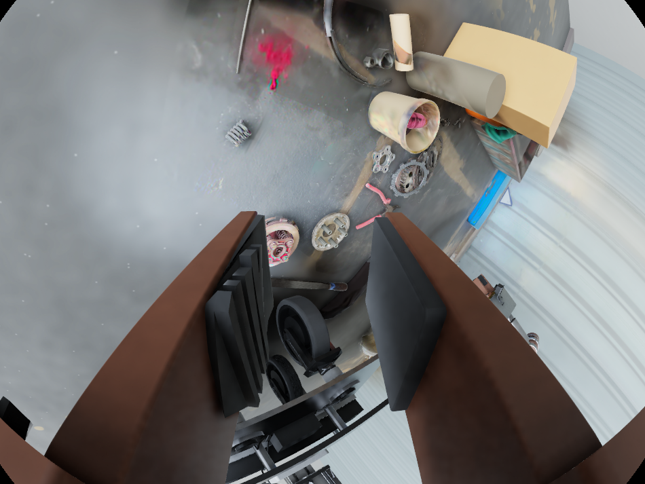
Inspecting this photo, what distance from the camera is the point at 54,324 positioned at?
0.317 metres

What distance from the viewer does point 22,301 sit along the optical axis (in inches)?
9.82

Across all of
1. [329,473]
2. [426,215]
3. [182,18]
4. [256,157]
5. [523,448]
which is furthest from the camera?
[426,215]

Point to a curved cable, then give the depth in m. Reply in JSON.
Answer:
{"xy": [327, 24], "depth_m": 0.316}

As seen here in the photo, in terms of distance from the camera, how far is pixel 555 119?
0.340 metres

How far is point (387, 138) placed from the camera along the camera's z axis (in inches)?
22.11

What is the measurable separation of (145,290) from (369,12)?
64.6 cm

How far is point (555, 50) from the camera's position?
300 millimetres

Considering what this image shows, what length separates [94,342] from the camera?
401mm

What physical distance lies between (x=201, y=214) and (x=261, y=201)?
0.371ft

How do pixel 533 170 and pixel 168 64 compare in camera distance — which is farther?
pixel 533 170

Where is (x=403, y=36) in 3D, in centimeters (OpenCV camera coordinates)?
(14.7, -37.1, 36.9)

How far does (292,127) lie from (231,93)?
0.408 feet

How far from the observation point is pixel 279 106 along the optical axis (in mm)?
380

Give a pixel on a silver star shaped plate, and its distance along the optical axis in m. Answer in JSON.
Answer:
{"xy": [381, 167], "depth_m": 0.597}

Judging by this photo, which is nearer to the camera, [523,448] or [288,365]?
[523,448]

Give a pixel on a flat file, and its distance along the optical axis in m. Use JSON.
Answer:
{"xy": [292, 284], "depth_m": 0.671}

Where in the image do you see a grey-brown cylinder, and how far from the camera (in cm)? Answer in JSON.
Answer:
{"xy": [433, 72], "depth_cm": 41.5}

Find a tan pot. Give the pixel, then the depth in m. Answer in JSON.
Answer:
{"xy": [391, 110], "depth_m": 0.432}

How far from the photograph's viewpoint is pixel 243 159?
403mm

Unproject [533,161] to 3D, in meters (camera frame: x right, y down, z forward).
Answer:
(1.293, -0.494, 1.233)

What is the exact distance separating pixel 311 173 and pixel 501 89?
1.342 ft
